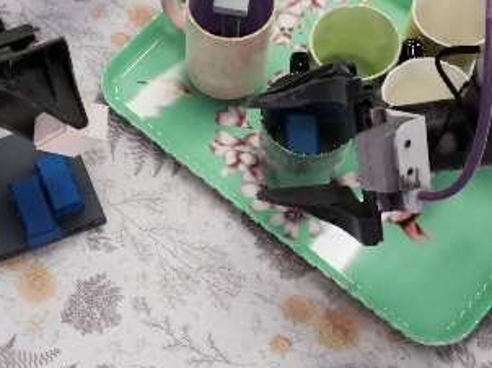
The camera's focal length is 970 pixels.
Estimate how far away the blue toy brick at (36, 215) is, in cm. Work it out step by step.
Real size: about 6.6 cm
Edge pixels: (22, 179), (46, 240)
Size in the image = sqrt((46 - 22)^2 + (240 - 179)^2) = 66 px
Distance = focal length * real size / size in the image = 970 * 6.6 / 66 = 97.0 cm
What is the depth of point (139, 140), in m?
1.009
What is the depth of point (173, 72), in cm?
103.4
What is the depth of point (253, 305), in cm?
92.5
